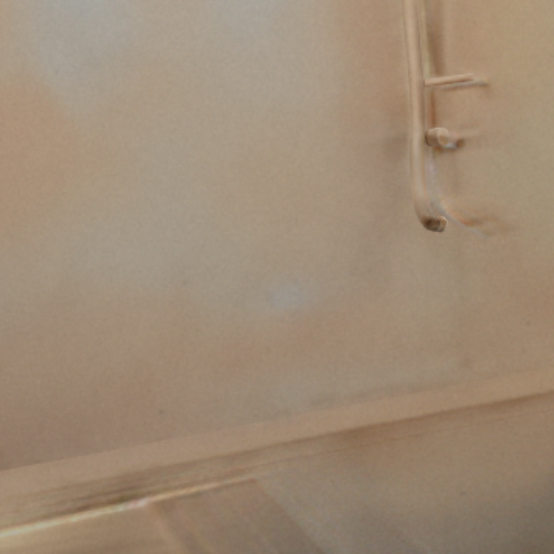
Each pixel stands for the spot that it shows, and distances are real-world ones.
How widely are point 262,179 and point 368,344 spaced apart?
1.121 feet

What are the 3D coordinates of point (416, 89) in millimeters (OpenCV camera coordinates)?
(215, -292, 1932)

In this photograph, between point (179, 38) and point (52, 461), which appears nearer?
point (179, 38)

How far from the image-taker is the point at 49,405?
194.9cm

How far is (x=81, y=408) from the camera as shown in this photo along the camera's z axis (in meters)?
1.964

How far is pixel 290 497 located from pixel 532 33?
84.3cm

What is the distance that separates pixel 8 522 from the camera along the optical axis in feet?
6.268

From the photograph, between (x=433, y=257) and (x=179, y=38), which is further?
(x=433, y=257)

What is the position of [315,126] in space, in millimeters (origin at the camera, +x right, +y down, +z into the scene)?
(59, -237, 1939)

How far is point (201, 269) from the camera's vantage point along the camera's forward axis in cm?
195.4

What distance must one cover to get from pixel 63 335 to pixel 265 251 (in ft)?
1.158

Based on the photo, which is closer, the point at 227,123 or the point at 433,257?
the point at 227,123

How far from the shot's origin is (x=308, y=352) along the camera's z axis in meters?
2.037

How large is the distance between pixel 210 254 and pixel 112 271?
16.0cm

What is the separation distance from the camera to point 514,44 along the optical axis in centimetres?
198.5

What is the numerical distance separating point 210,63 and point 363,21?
0.811ft

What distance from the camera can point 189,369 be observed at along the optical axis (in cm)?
199.3

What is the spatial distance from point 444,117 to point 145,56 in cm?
49.4

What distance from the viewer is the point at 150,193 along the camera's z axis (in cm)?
190.1

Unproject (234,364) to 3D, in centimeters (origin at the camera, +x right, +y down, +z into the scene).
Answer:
(-7.1, 14.5, 201.0)

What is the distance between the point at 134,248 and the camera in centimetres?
191.7
